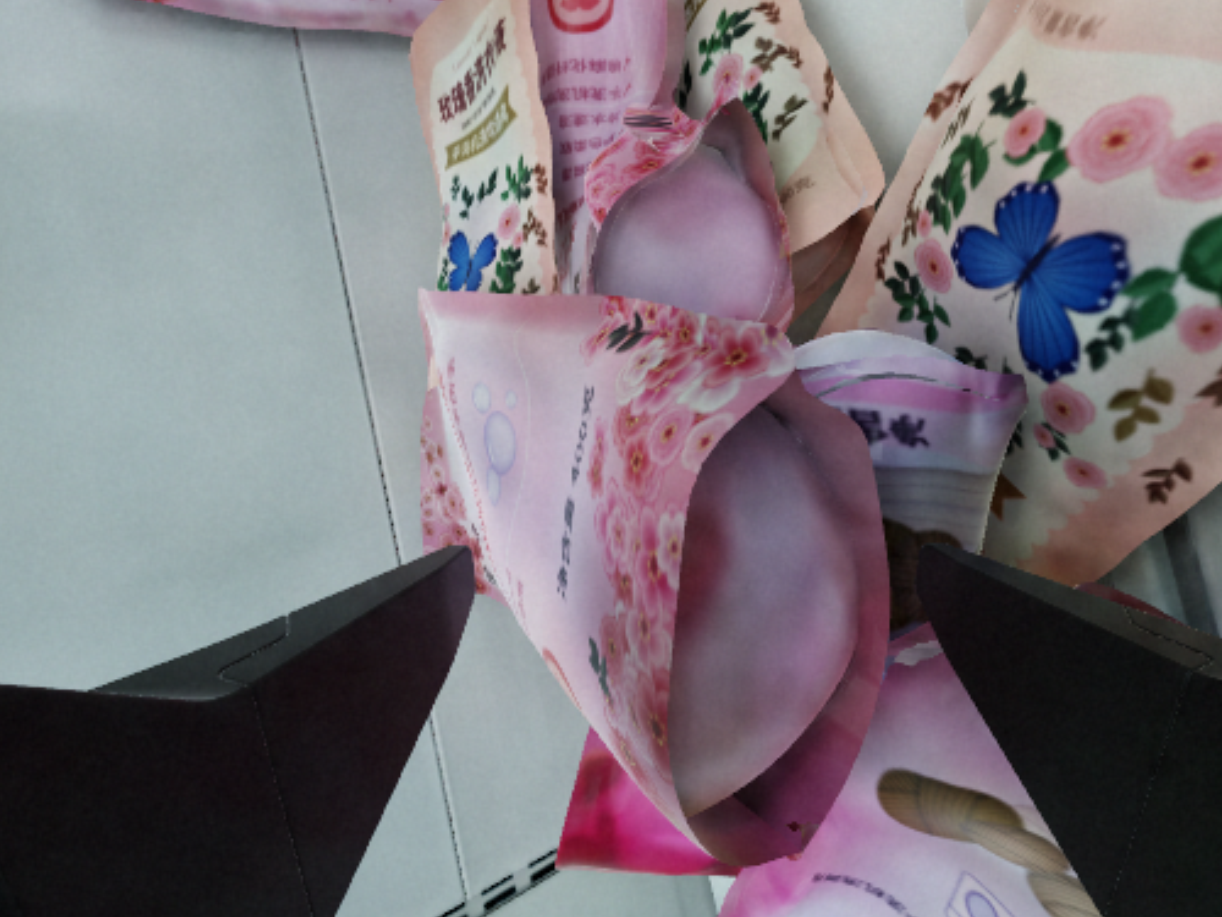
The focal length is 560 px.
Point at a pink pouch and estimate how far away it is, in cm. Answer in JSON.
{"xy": [717, 649], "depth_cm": 8.9}
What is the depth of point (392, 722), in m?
0.079
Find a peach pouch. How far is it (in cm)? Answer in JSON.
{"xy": [470, 77], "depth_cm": 22.9}
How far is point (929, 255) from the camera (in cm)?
14.2
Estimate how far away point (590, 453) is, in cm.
11.2
